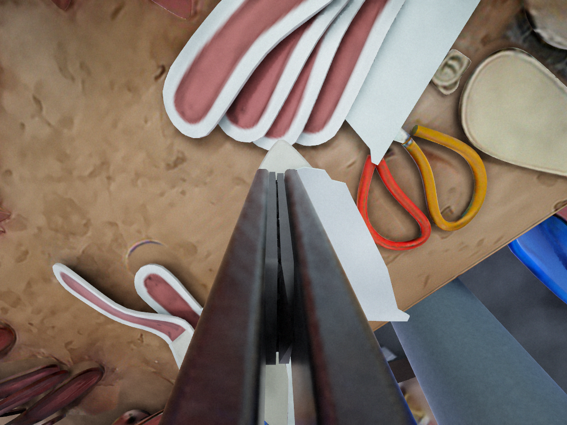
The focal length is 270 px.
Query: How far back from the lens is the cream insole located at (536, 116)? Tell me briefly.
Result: The camera is separated from the cream insole located at (536, 116) by 9.0 inches.
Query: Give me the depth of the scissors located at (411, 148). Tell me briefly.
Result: The depth of the scissors located at (411, 148) is 9.3 inches.
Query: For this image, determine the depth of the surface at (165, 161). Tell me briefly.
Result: Seen from the camera, the surface at (165, 161) lies at a depth of 9.8 inches.
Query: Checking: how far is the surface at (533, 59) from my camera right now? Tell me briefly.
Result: The surface at (533, 59) is at a depth of 8.3 inches.
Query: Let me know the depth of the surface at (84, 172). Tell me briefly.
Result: Relative to the camera, the surface at (84, 172) sits at a depth of 10.0 inches.
